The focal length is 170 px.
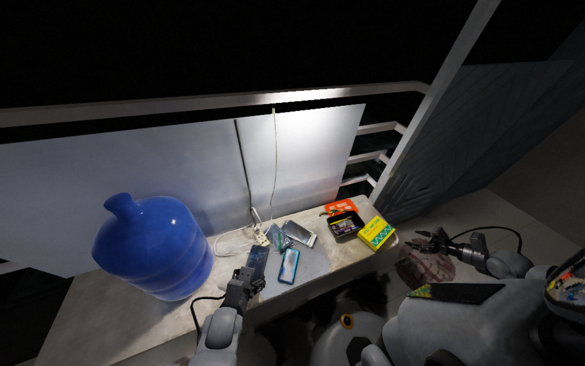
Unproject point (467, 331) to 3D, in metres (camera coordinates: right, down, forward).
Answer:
(0.259, 0.219, 0.251)

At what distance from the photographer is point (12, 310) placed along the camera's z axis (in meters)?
0.688

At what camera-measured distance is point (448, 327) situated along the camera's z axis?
27.7cm

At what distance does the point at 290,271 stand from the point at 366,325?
0.542 metres

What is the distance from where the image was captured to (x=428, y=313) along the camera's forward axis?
12.89 inches

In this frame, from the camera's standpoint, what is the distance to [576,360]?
19.5 cm

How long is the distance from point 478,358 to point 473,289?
5.35 inches

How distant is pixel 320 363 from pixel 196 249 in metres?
0.806

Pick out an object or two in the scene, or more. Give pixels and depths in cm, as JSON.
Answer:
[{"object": "translucent plastic packet", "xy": [282, 239], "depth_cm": 90.2}, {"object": "black smartphone", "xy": [299, 230], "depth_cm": 93.9}, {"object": "yellow multimeter box", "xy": [376, 230], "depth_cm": 93.9}, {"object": "black tool case", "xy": [356, 220], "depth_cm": 100.3}, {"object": "grey repair mat", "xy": [316, 264], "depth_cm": 83.9}, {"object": "orange plastic container lid", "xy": [340, 206], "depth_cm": 110.4}]

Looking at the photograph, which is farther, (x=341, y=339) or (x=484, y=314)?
(x=341, y=339)

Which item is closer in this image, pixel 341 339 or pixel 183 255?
pixel 183 255

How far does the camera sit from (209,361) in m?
0.343

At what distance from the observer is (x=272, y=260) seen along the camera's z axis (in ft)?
2.768

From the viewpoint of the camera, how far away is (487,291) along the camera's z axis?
0.294 meters

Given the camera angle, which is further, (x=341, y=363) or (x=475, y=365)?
(x=341, y=363)

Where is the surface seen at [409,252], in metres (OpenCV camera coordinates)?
(1.028, 0.608, 1.488)

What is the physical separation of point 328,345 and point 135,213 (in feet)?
3.377

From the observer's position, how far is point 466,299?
0.967 ft
